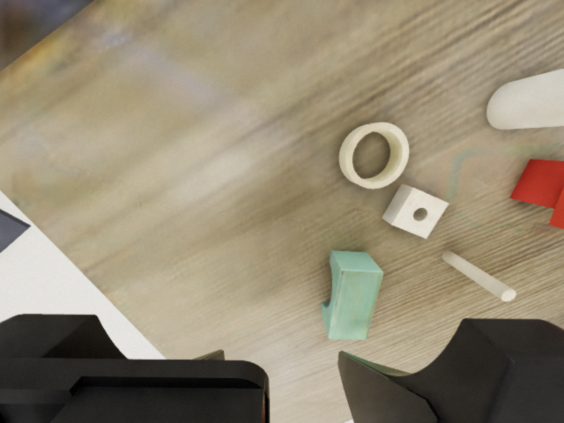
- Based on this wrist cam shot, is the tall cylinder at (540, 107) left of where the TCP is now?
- nope
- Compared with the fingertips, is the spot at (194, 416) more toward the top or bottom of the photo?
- bottom
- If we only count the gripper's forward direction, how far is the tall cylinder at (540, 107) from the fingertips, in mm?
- about 19 mm
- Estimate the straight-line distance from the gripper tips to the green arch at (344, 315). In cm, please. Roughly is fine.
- about 5 cm
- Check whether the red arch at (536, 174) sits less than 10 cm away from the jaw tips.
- nope
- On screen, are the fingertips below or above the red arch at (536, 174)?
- below
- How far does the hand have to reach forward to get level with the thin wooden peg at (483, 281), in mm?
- about 16 mm
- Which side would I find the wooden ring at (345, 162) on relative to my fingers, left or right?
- right
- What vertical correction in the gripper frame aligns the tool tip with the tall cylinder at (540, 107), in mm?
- 150 mm up
